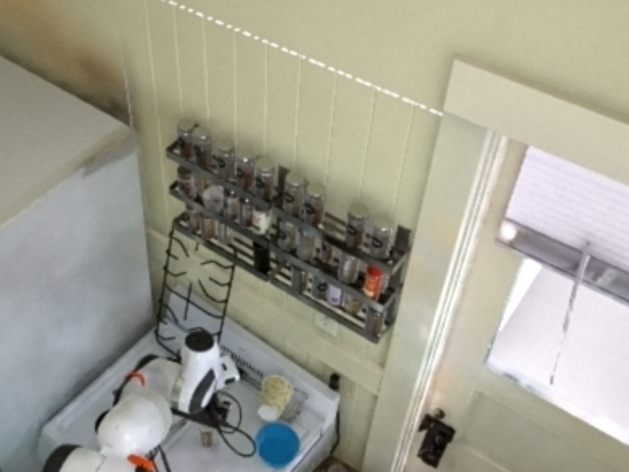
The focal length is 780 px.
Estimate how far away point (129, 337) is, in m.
2.446
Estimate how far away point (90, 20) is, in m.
1.923
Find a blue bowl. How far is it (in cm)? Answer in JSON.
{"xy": [277, 451], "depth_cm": 208.8}
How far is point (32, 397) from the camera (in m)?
2.151
